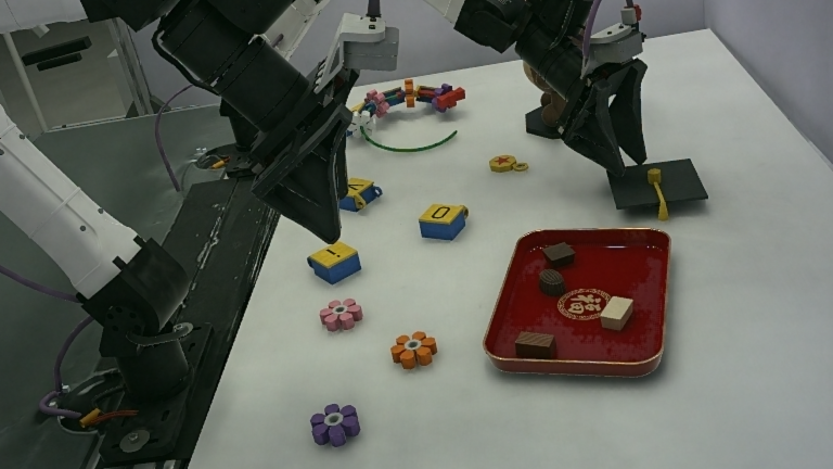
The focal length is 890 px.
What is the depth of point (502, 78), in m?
1.540
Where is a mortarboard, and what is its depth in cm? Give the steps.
Pixel: (641, 188)
Edge pixels: (614, 197), (703, 186)
Apparent size = √((703 − 614)² + (197 − 186)²) = 90 px
Physical size ≈ 10.4 cm
Depth = focal length × physical size / apparent size = 890 × 10.4 / 90 = 102.8 cm
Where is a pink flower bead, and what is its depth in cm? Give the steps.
Pixel: (335, 316)
Edge pixels: (320, 317), (362, 312)
Apparent size = √((362 − 320)² + (317 − 312)²) = 42 px
Physical size ≈ 4.6 cm
Depth = focal length × physical size / apparent size = 890 × 4.6 / 42 = 97.5 cm
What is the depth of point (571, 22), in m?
1.045
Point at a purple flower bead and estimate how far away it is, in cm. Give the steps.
Pixel: (320, 423)
Edge pixels: (311, 431), (357, 419)
Apparent size = √((357 − 311)² + (431 − 419)²) = 48 px
Physical size ≈ 4.2 cm
Depth = focal length × physical size / apparent size = 890 × 4.2 / 48 = 77.9 cm
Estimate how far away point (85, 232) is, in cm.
79.8
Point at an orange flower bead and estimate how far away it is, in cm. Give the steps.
Pixel: (412, 353)
Edge pixels: (392, 356), (436, 344)
Apparent size = √((436 − 392)² + (356 − 344)²) = 46 px
Physical size ≈ 4.4 cm
Depth = focal length × physical size / apparent size = 890 × 4.4 / 46 = 85.1 cm
